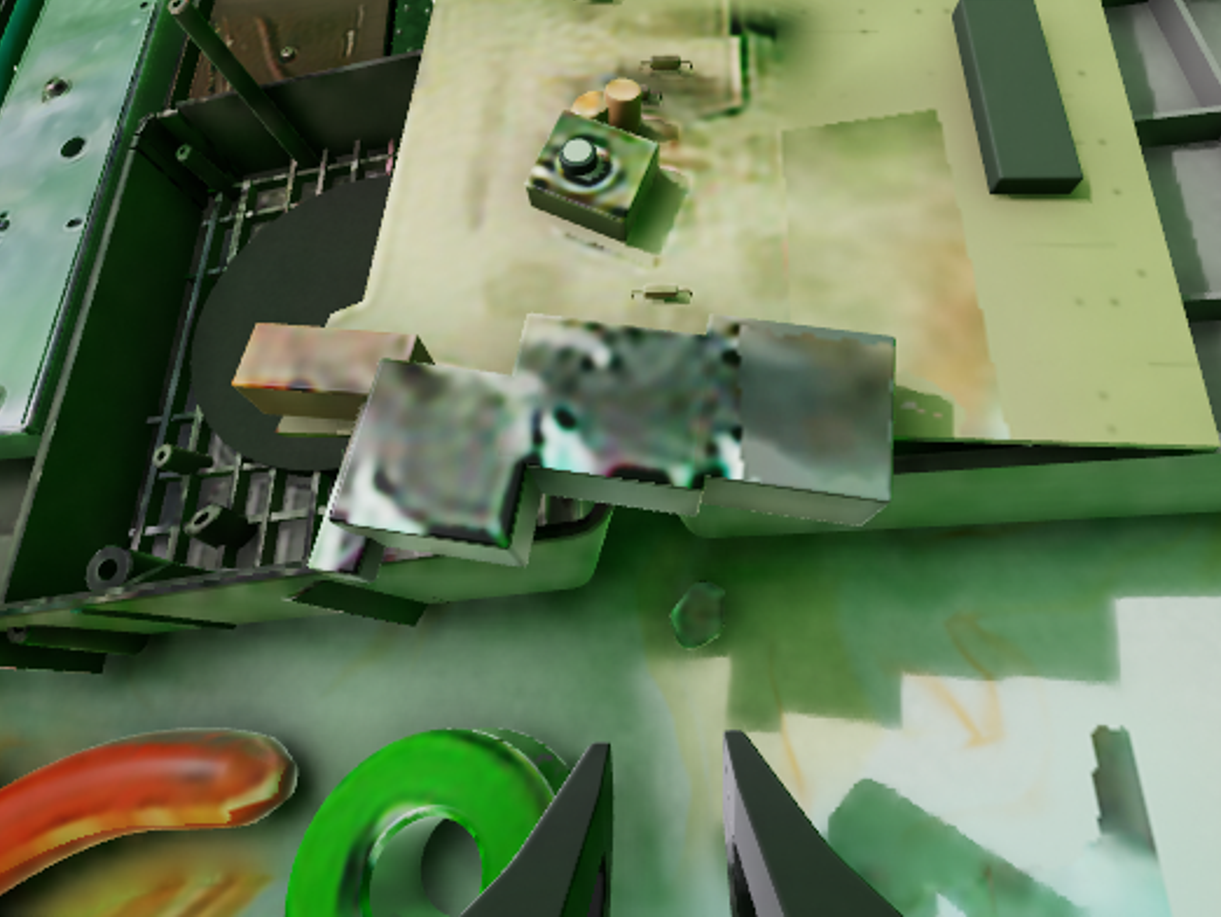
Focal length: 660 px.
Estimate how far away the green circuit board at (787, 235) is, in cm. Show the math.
Real size ≈ 12.3 cm
Edge pixels: (367, 285), (1152, 193)
Size in pixels = √((1152 − 367)² + (285 − 193)²) = 790 px
Depth = focal length × real size ÷ size in pixels = 660 × 12.3 ÷ 790 = 10.3 cm
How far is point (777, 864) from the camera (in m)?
0.066
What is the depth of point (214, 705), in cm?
15.2
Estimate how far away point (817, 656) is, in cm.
13.4
